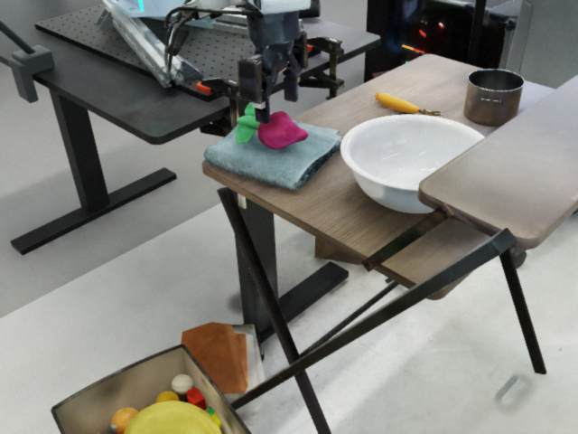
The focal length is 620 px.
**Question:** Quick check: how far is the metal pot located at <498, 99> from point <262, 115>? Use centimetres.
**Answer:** That's roughly 40.4cm.

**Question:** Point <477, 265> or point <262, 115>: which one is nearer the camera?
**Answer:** Point <477, 265>.

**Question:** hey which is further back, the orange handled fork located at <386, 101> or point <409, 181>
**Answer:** It would be the orange handled fork located at <386, 101>.

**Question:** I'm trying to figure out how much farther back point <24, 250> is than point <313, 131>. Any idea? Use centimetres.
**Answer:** Close to 89.2cm.

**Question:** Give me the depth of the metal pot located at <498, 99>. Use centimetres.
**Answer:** The metal pot located at <498, 99> sits about 102.9cm away.

